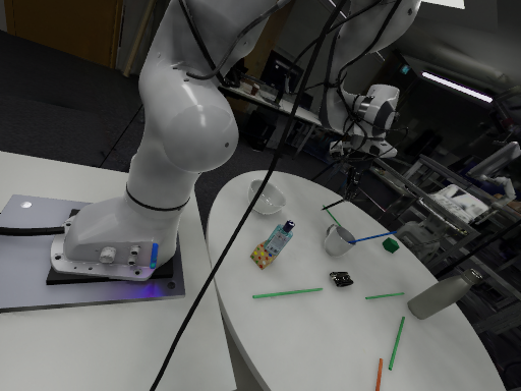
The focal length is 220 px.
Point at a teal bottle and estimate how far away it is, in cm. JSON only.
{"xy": [276, 246], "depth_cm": 59.9}
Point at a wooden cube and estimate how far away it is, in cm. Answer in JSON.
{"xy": [262, 258], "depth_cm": 62.0}
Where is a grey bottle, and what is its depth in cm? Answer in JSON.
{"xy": [425, 308], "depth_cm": 76.5}
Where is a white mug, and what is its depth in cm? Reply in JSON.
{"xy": [337, 244], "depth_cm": 79.6}
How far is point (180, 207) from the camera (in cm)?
40.6
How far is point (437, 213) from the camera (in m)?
2.132
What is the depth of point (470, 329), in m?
0.904
